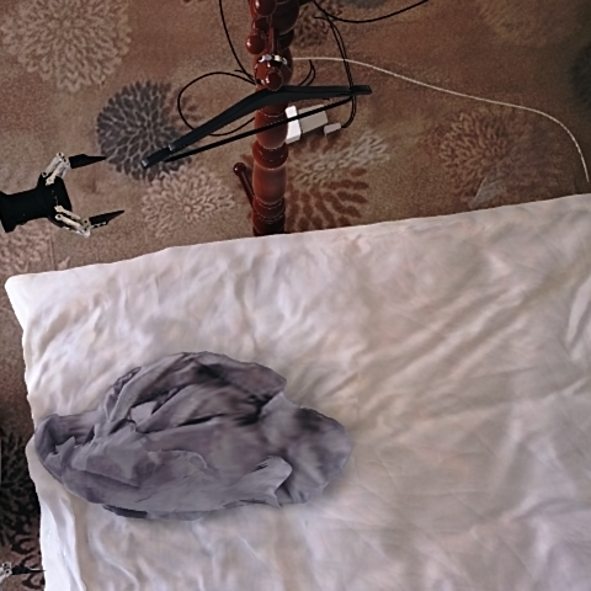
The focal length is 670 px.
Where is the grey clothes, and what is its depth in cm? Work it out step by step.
Location: (249, 430)
Endpoints: (37, 455), (332, 418)
Apparent span = sqrt((332 - 37)**2 + (455 - 418)**2) = 297 px
Actual span ~ 68.3 cm
Depth = focal length * actual span / apparent span = 670 * 68.3 / 297 = 154.1 cm
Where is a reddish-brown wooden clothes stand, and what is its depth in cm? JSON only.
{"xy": [265, 201], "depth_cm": 178.3}
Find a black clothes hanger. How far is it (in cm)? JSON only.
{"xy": [251, 106], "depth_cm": 109.2}
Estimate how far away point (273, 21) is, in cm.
101.5
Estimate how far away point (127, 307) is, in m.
1.655
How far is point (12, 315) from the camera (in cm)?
220.4
